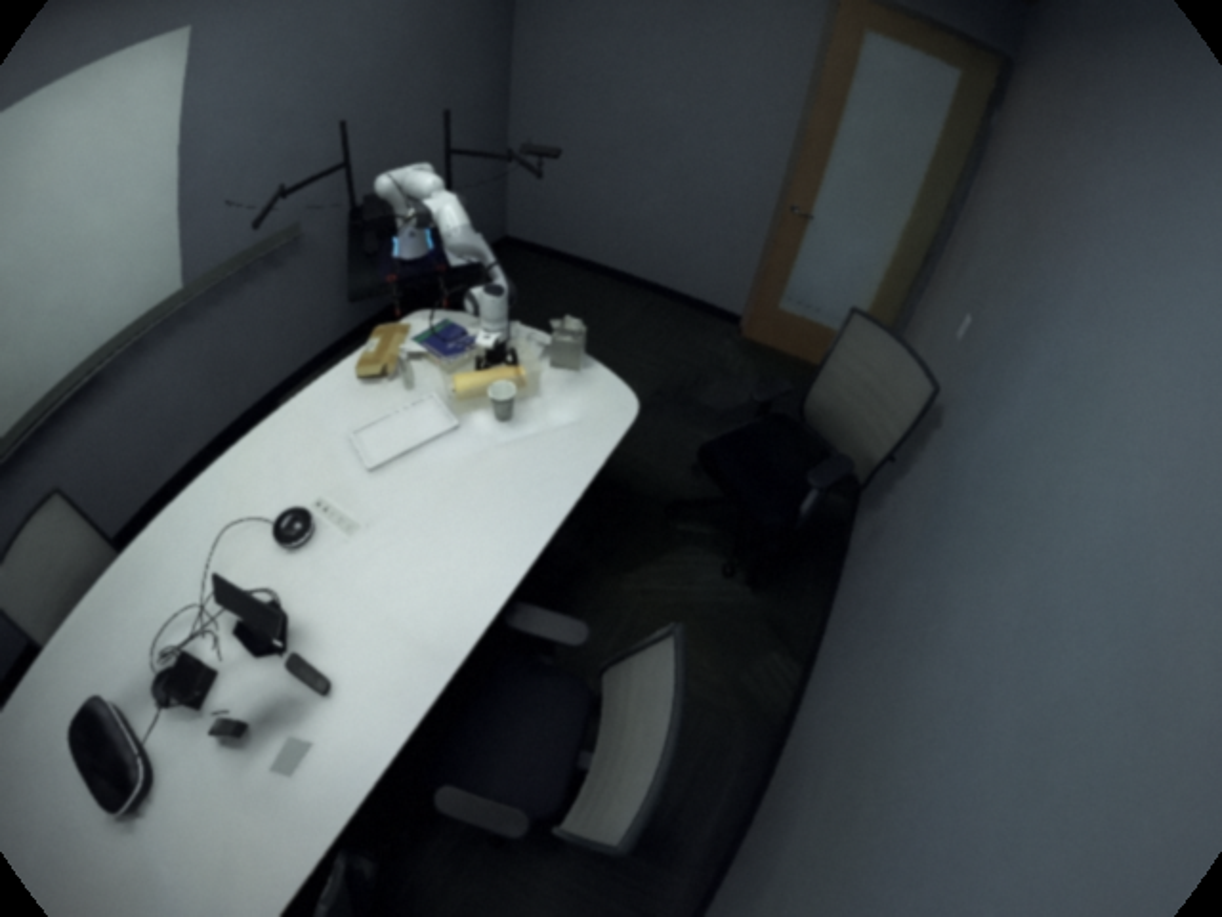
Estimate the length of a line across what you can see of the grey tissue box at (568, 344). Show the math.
Actual size: about 19.9 cm
Edge pixels: (568, 315), (568, 370)
Size in the image = 370 - 315 = 55 px
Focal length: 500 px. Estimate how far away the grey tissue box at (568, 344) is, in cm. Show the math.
Depth = focal length * actual size / size in the image = 500 * 19.9 / 55 = 180.9 cm
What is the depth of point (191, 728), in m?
0.795
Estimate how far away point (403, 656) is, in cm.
104.7
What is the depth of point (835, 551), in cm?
224.4
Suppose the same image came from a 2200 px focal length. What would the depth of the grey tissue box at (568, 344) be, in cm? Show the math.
Depth = focal length * actual size / size in the image = 2200 * 19.9 / 55 = 796.0 cm
